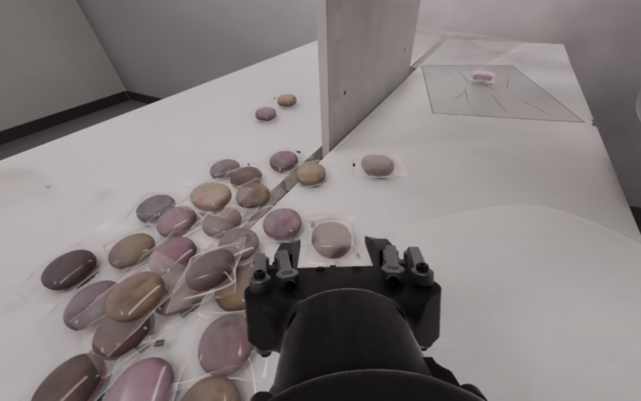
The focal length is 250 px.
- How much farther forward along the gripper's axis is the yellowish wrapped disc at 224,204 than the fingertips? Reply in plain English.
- The forward offset of the yellowish wrapped disc at 224,204 from the gripper's fingertips along the gripper's pointing direction is 65 millimeters.
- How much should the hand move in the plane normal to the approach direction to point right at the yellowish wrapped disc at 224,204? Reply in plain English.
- In the gripper's own frame, pointing the fingers straight at the yellowish wrapped disc at 224,204 calls for a shift of 126 millimeters to the left and 24 millimeters up.
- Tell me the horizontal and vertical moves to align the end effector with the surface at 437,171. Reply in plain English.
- In the plane perpendicular to the gripper's axis, the tool must move to align with the surface at 437,171 by 167 millimeters to the right and 61 millimeters up.
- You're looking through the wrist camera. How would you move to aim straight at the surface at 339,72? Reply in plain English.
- The end effector points straight at the surface at 339,72 after shifting 16 millimeters to the right and 211 millimeters up.
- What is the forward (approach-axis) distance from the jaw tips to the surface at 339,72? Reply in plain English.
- The approach depth from the fingertips to the surface at 339,72 is about 175 millimeters.
